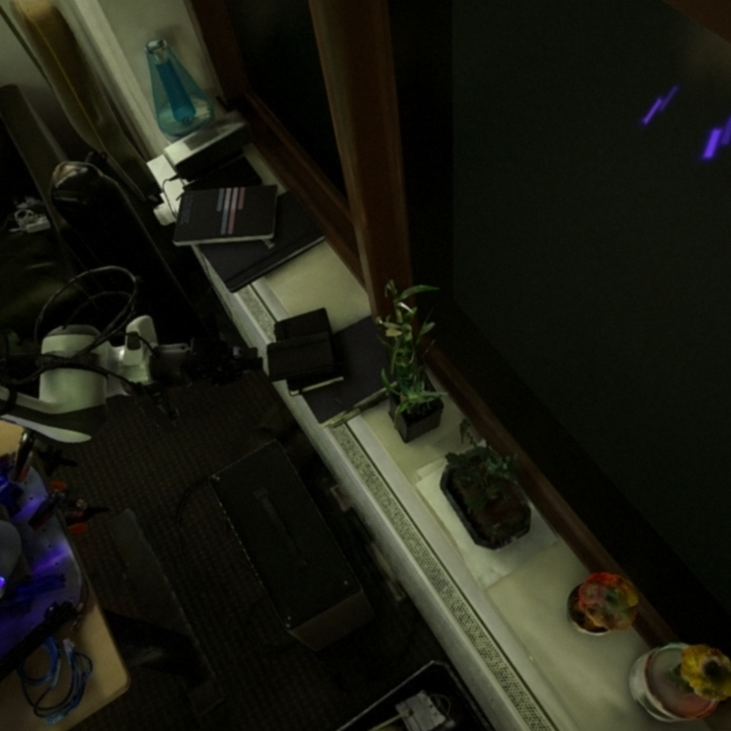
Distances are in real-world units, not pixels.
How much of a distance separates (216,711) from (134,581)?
0.446 m

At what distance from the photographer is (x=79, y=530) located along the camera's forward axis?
1408mm

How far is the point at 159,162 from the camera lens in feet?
5.514

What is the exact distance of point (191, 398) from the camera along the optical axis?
7.838 feet

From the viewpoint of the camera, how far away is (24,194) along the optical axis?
7.738 ft

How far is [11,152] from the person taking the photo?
7.353ft

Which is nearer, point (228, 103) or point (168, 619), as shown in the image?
point (228, 103)

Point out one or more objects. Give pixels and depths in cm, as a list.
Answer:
- yellow cactus [680,681]: 76.0 cm
- large black box [249,486]: 173.3 cm
- black notebook [303,362]: 109.1 cm
- book [200,217]: 129.5 cm
- translucent blue container [171,79]: 129.1 cm
- green plant [494,520]: 92.2 cm

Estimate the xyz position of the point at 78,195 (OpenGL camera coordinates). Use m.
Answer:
(-0.730, 0.432, -1.700)

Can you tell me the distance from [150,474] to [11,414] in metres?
1.386

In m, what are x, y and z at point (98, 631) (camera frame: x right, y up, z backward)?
(-0.494, -0.493, -1.234)

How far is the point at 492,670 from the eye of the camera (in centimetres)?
104.6

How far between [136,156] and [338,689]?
169.8 centimetres

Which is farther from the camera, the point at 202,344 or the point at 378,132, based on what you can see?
the point at 202,344

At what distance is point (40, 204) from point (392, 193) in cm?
201.7

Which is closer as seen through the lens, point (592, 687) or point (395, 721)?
point (592, 687)

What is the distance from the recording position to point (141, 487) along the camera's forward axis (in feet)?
7.369

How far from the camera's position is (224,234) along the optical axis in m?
1.265
